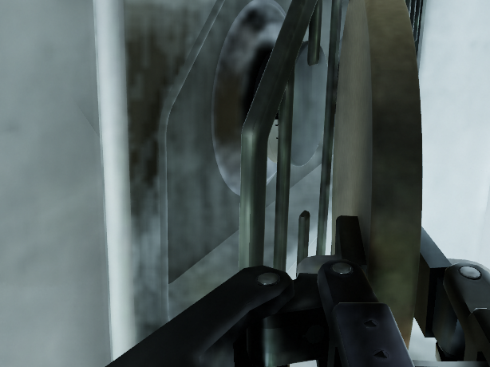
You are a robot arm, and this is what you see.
What vertical jog, in the gripper frame, puts the fingertips in line with the stovetop grate seen at (306,6)?
Answer:
Aligning the fingers with the stovetop grate seen at (306,6), as seen in the wrist camera, takes a vertical move of 3.2 inches up.
Tell me which way, left or right, the TCP should go for the stovetop grate seen at (306,6).
Answer:
Relative to the end effector, the stovetop grate seen at (306,6) falls on the left.
How much more must the gripper move forward for its fingers to be level with the stovetop grate seen at (306,6)?
Answer:
Along the gripper's pointing direction, the stovetop grate seen at (306,6) lies ahead of the fingertips by 3.3 inches.
